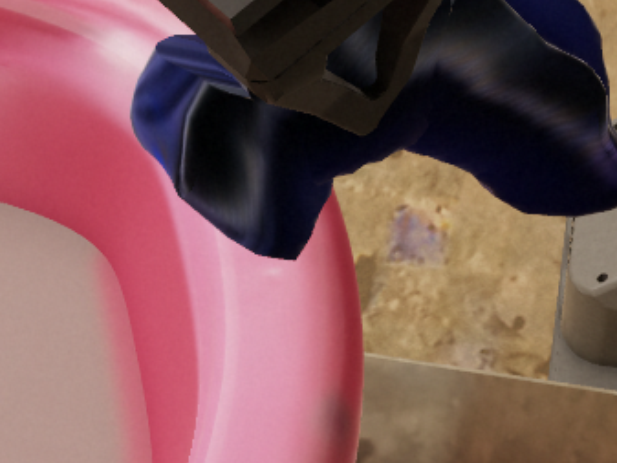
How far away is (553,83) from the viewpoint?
1.360ft

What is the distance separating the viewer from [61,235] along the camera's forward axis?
2.239 ft

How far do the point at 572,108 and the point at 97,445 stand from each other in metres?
0.276

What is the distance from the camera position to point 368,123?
1.310 feet

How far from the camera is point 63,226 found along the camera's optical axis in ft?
2.248

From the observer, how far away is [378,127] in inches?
15.94

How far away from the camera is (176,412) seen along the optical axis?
586 mm

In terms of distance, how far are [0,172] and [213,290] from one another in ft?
0.602

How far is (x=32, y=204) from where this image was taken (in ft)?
2.252

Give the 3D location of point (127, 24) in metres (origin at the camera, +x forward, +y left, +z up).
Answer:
(0.598, 0.068, 0.077)

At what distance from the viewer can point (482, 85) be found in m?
0.408

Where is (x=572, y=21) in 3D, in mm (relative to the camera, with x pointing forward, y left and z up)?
(428, -71, 57)

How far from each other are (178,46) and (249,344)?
5.19 inches

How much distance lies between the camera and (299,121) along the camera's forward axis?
39.7 centimetres

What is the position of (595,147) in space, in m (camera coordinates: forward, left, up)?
(0.432, -0.078, 0.023)
